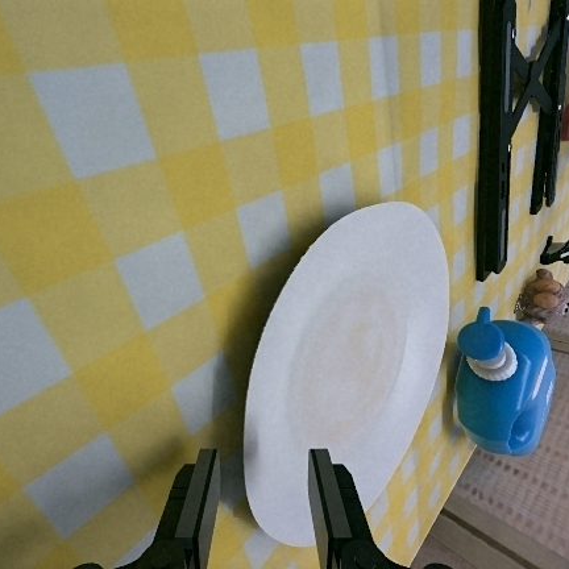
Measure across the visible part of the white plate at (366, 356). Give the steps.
True size ≈ 19.2 cm
Edges: (286, 543), (400, 201)
Size in the image = sqrt((400 - 286)^2 + (543 - 201)^2) = 360 px
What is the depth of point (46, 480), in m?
0.111
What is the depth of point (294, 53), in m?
0.144
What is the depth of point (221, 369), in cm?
15.0
